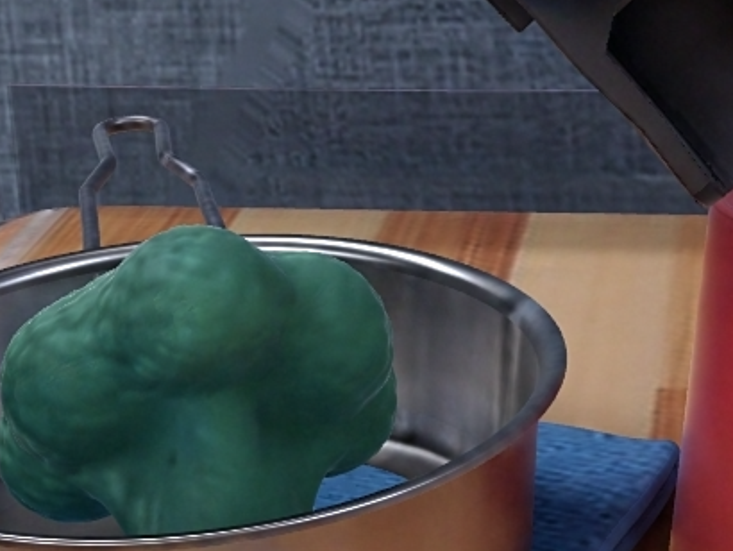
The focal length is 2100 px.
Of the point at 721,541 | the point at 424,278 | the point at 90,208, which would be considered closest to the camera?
the point at 721,541

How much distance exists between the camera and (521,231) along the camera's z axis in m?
0.43

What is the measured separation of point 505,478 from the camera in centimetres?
25.0

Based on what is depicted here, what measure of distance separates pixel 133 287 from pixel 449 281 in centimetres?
6.6

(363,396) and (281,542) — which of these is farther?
(363,396)

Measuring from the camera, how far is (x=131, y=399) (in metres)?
0.25

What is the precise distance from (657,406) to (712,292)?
71 millimetres

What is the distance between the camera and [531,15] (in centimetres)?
21.6

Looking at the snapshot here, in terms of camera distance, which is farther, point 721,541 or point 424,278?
point 424,278

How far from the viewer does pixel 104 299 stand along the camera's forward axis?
24.6 cm

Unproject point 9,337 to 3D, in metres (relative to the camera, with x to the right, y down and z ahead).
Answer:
(-0.051, 0.009, 0.303)

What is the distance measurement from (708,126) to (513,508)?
5.4 cm

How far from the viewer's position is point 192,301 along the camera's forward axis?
23.7 cm

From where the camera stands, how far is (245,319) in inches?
9.44

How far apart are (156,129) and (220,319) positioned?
130mm

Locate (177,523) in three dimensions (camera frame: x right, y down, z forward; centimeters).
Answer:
(-2.2, 2.9, 24.6)

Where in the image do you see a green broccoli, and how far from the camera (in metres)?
[197,432], 0.247 metres

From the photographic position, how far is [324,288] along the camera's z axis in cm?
25.2
